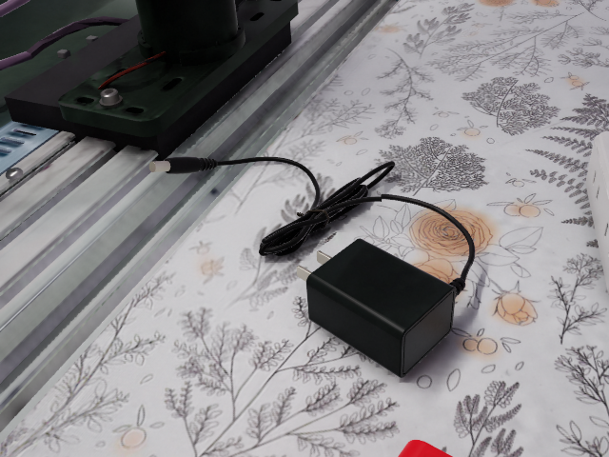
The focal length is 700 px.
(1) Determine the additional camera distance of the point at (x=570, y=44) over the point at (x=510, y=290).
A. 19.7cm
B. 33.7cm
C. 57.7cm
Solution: A. 19.7cm
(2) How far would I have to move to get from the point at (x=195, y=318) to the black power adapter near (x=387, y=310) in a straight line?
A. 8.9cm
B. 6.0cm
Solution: A. 8.9cm
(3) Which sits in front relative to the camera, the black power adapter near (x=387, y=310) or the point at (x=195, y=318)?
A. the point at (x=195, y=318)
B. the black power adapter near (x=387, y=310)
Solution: B. the black power adapter near (x=387, y=310)
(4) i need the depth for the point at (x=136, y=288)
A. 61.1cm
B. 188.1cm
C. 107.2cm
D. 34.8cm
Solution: D. 34.8cm
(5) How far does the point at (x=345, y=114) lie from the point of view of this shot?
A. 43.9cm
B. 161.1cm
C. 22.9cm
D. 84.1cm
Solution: A. 43.9cm
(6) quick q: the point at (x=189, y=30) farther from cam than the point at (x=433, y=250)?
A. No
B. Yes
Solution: B. Yes
